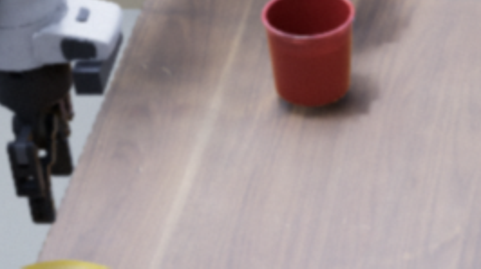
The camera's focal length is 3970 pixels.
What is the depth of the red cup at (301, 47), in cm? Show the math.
Actual span ≈ 8.0 cm
Edges: (269, 47), (350, 47)
Span in the image = 350 − 269 = 81 px
Depth = focal length × actual span ÷ span in the image = 3970 × 8.0 ÷ 81 = 392.1 cm
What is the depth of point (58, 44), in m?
3.494
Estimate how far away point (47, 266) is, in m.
3.633
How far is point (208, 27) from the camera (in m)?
4.058
